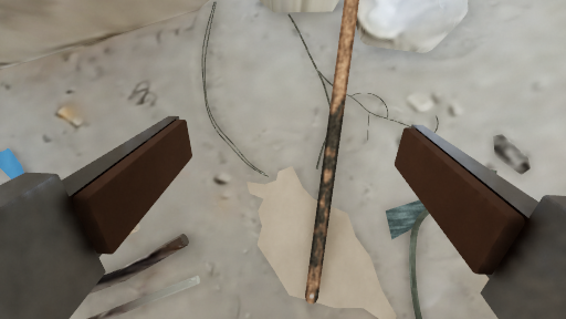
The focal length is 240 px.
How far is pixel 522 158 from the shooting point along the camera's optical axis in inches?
8.89

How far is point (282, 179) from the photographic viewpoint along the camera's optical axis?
0.229 meters

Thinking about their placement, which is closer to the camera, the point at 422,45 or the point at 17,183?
the point at 17,183

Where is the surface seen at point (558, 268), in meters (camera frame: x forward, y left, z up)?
(0.037, -0.042, -0.017)

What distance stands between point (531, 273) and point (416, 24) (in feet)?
0.749

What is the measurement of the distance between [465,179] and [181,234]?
0.224 meters

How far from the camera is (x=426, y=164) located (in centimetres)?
6.8

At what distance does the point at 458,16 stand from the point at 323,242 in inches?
9.31

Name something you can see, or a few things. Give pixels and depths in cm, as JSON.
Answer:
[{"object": "long rusty metal strip", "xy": [336, 116], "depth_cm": 20.4}, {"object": "torn beige paper", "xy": [280, 224], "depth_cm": 22.6}, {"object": "small grey fragment", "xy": [504, 153], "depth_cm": 22.6}, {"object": "long thin rods", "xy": [116, 312], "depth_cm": 20.0}]

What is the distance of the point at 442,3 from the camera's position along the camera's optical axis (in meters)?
0.213

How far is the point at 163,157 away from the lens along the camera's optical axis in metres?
0.070

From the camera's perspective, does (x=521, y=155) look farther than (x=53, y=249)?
Yes

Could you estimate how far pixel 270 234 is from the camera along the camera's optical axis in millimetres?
225

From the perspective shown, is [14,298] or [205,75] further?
[205,75]

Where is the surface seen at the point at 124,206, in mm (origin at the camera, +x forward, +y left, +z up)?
(55, 36, -11)

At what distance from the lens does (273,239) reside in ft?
0.737

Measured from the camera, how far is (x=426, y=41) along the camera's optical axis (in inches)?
8.49

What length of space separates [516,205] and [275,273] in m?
0.208
